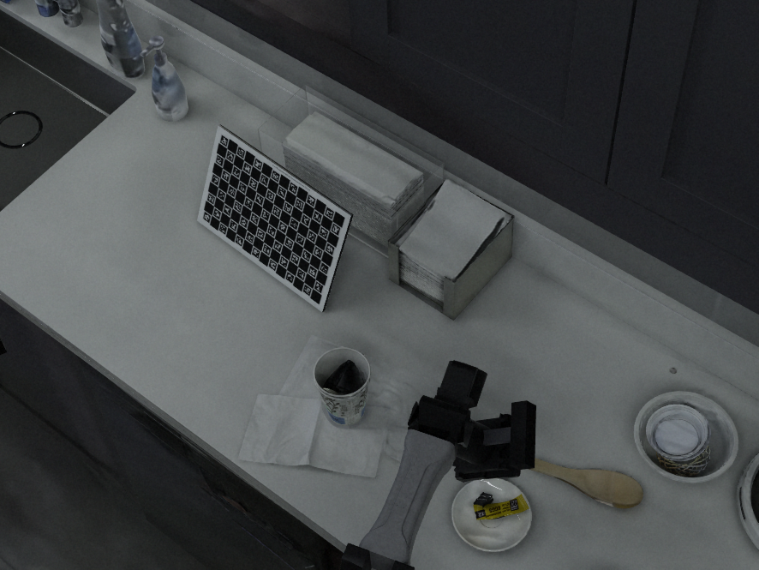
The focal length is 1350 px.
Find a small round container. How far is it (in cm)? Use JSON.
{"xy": [679, 441], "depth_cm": 206.9}
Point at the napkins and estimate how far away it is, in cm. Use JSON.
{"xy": [455, 227], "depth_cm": 226.4}
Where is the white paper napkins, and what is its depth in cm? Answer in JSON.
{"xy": [303, 429], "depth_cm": 216.5}
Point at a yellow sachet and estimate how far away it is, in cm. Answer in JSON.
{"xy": [481, 513], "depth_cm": 205.0}
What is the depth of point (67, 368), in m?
2.564
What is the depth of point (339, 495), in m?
2.098
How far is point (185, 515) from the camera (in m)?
2.631
